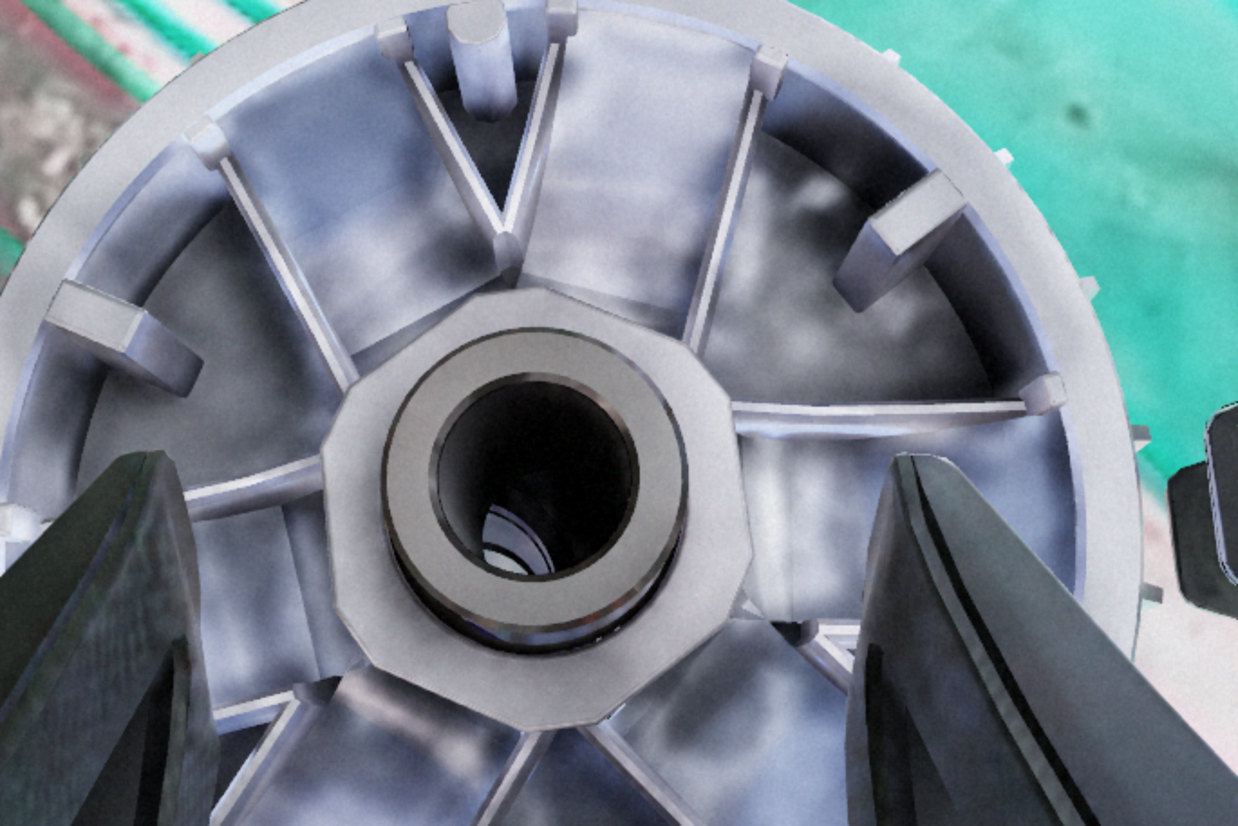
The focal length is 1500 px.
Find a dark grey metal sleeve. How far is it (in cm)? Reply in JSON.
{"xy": [581, 400], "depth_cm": 12.1}
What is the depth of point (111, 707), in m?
0.08
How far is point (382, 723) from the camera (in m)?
0.15
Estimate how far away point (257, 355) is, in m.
0.16
